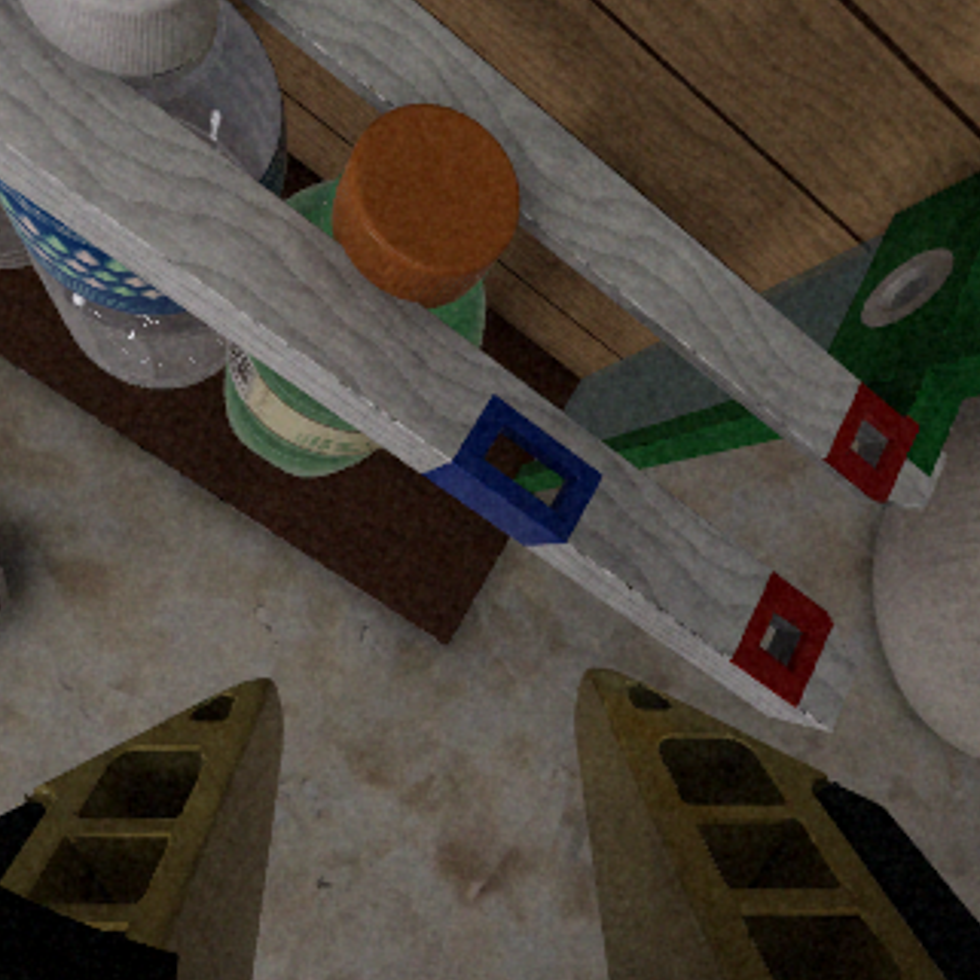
how much distance between gripper fingers and the spot at (x=963, y=306)
a. 47 cm
b. 82 cm
c. 15 cm
d. 27 cm
Answer: c
I need the distance between the fingertips and the spot at (x=438, y=276).
a. 7 cm
b. 13 cm
c. 2 cm
d. 3 cm
Answer: a
